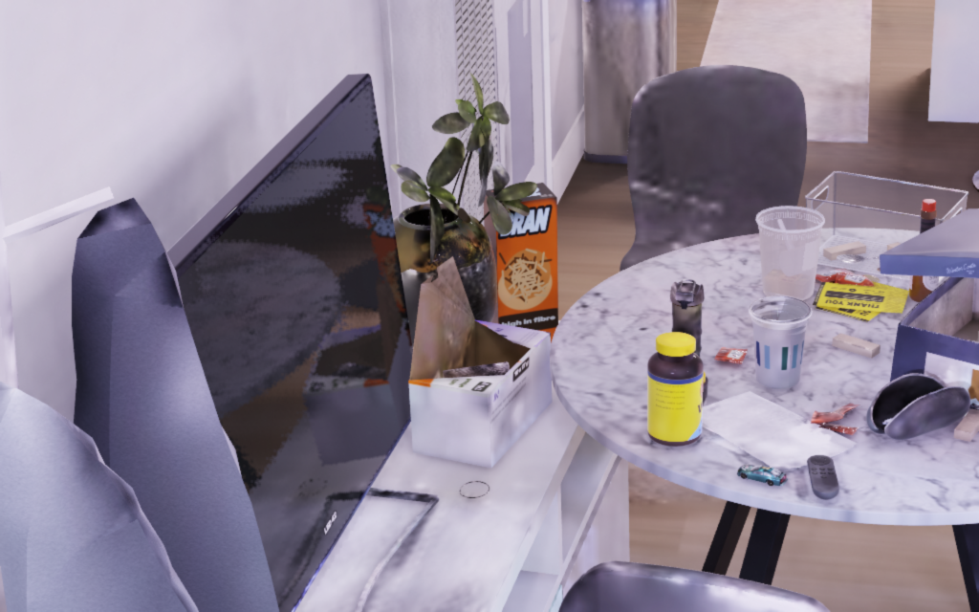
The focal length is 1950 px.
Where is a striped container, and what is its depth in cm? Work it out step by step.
Pixel: (777, 351)
Edges: (754, 352), (802, 354)
Apparent size = √((802 − 754)² + (354 − 352)²) = 48 px
Real size ≈ 7.5 cm
Depth = focal length × real size ÷ apparent size = 1950 × 7.5 ÷ 48 = 304.7 cm
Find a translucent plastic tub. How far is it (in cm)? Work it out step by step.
Pixel: (797, 275)
Edges: (760, 248), (818, 255)
Apparent size = √((818 − 760)² + (255 − 248)²) = 58 px
Real size ≈ 9.9 cm
Depth = focal length × real size ÷ apparent size = 1950 × 9.9 ÷ 58 = 332.8 cm
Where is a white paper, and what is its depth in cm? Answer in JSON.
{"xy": [780, 450], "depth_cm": 286.5}
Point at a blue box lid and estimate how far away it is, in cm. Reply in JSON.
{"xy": [955, 258], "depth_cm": 290.1}
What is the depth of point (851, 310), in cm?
331.2
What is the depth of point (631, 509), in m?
4.199
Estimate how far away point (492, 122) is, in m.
4.266
